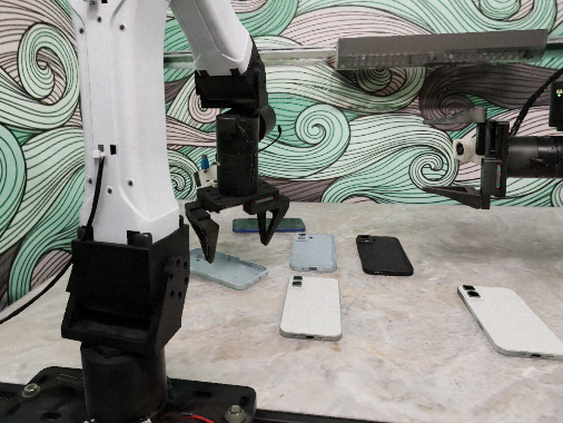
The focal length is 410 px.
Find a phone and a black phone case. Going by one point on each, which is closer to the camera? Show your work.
Phone: at (504, 307), depth ≈ 50.5 cm
Black phone case: at (389, 247), depth ≈ 69.9 cm
Comparison: 50.5 < 69.9
Closer to the camera: phone
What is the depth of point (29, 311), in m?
0.540
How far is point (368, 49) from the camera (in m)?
0.855
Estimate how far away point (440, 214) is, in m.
0.913
